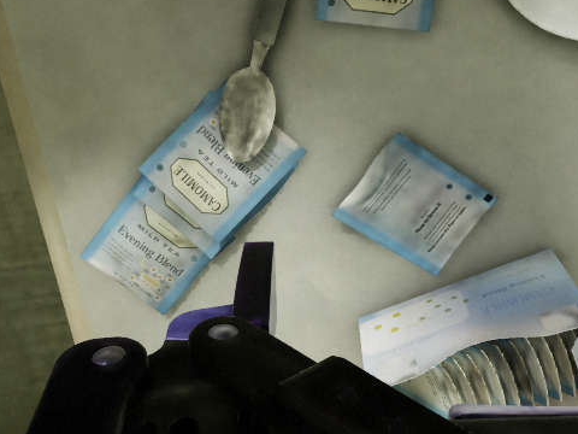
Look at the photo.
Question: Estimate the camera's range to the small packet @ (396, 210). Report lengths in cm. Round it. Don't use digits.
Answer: forty centimetres

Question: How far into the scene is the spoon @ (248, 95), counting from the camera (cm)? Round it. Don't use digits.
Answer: thirty-eight centimetres

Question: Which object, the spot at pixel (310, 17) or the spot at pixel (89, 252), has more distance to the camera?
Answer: the spot at pixel (89, 252)

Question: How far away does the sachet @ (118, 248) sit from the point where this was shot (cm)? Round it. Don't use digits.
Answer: forty-two centimetres

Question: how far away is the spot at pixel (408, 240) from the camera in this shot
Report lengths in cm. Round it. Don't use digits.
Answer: forty-one centimetres

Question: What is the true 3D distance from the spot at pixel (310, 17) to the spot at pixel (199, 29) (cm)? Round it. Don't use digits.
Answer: six centimetres

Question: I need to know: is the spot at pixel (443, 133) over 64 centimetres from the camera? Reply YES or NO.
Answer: NO

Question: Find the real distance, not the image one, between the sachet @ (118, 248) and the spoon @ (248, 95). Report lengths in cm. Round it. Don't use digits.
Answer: thirteen centimetres

